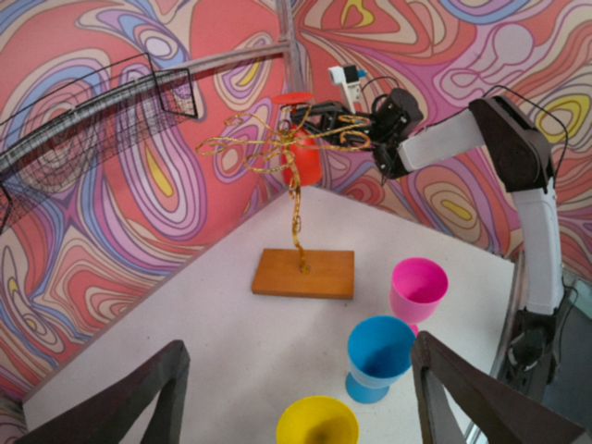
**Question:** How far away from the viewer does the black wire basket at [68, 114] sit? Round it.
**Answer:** Approximately 22 cm.

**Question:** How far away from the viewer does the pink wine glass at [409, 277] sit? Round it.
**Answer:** Approximately 39 cm.

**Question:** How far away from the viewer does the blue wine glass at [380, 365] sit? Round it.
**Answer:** Approximately 33 cm.

